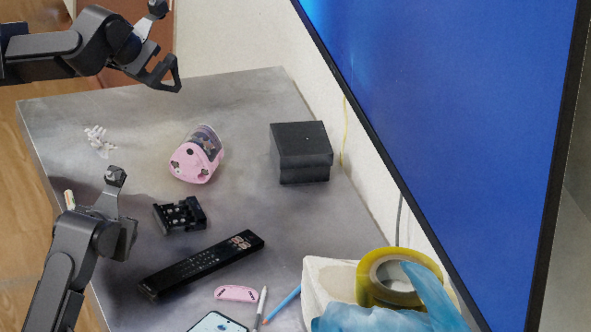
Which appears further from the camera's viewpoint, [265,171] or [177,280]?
[265,171]

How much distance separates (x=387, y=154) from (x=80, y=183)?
2.282ft

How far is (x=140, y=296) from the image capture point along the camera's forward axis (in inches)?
146.24

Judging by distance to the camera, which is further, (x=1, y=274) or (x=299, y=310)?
(x=1, y=274)

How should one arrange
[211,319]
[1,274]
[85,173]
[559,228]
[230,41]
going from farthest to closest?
[1,274], [230,41], [85,173], [211,319], [559,228]

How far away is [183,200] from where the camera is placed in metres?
3.899

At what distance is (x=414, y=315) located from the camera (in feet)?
11.387

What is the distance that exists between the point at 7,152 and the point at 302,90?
1485mm

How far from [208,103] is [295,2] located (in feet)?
1.324

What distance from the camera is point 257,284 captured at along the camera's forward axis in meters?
3.759

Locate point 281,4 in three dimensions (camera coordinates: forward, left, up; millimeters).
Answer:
(4305, 27, 305)

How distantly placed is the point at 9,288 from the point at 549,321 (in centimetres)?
209.7

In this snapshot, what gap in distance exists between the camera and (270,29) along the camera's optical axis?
4394 millimetres

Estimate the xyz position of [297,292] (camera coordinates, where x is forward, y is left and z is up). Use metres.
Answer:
(3.743, -0.004, -0.208)

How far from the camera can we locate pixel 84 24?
12.321 feet

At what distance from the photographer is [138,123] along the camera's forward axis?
4.108 metres

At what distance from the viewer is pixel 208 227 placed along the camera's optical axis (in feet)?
12.713
